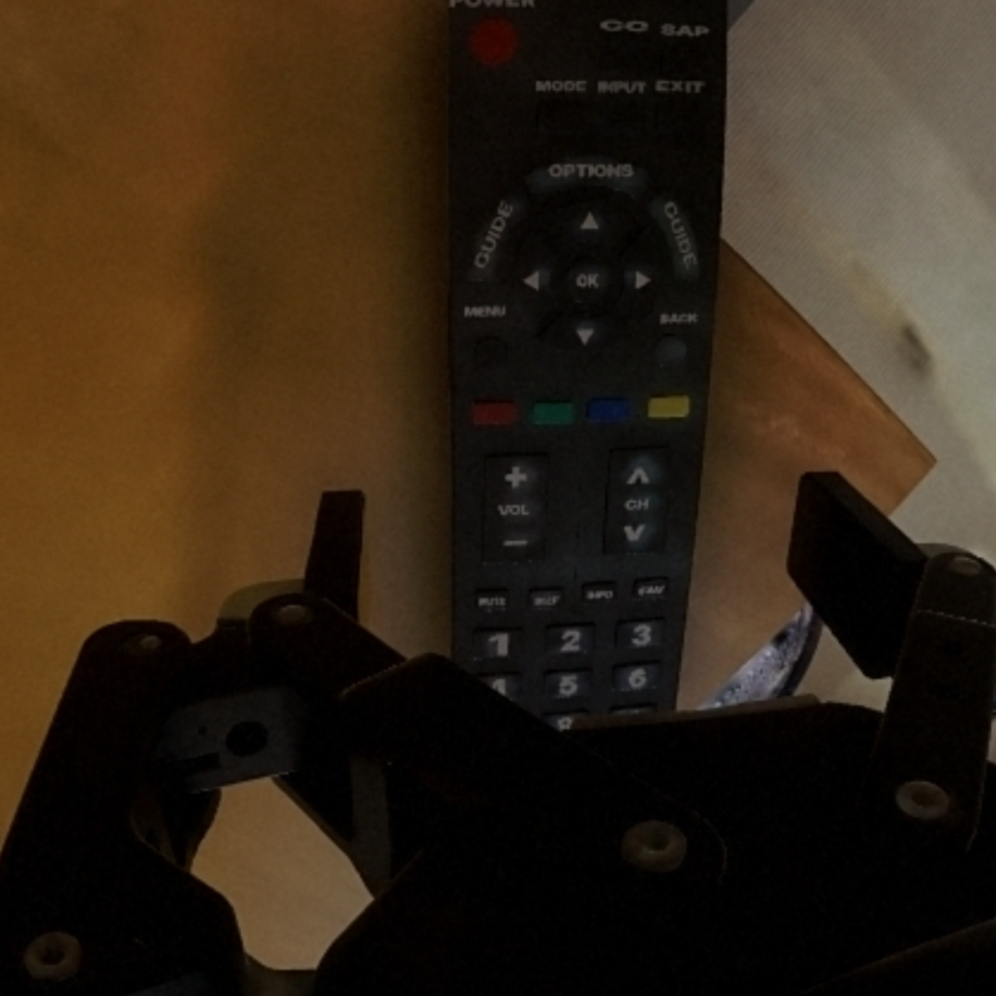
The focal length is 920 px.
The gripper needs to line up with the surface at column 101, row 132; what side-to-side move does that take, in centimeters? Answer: 9.0 cm to the left
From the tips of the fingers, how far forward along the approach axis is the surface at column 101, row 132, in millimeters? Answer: approx. 22 mm
